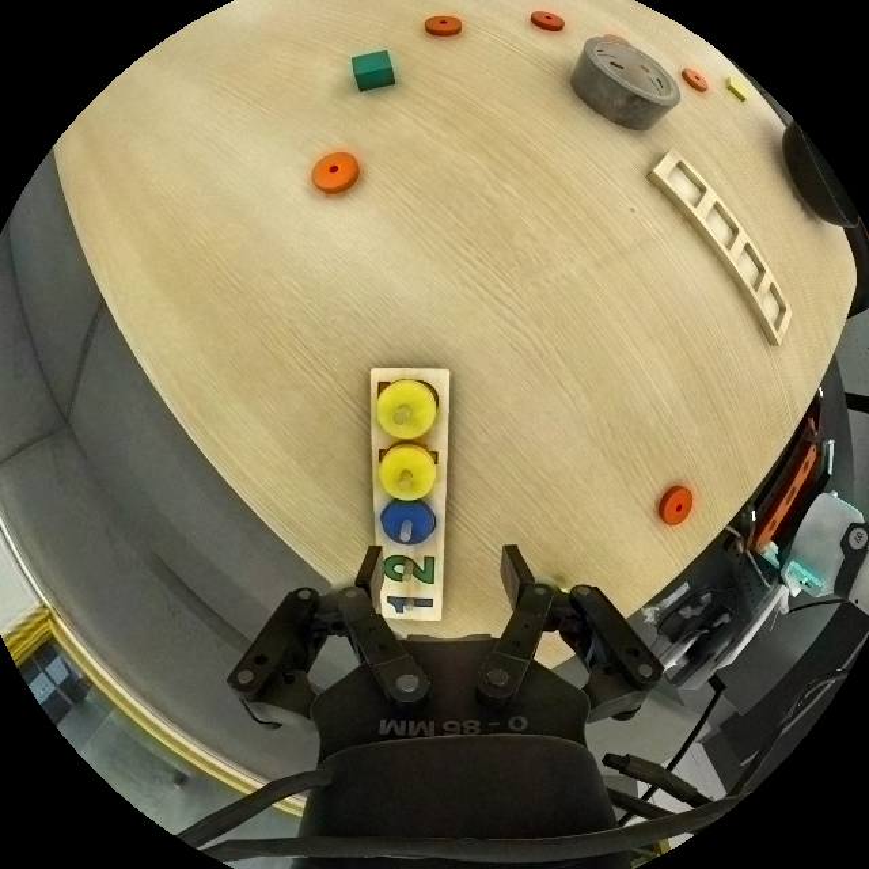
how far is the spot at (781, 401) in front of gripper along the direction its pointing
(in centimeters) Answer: The spot at (781, 401): 6.4cm.
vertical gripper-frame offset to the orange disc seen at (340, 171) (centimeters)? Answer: 25.6cm up.
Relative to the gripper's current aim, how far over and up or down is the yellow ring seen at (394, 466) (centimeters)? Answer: The move is 3.0cm left and 3.9cm up.
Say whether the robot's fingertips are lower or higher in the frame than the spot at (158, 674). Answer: The robot's fingertips are higher in the frame.
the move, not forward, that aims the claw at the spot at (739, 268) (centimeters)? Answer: Shift 27.5cm right and 21.3cm up.
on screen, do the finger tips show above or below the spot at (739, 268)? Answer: The finger tips appear below the spot at (739, 268) in the picture.
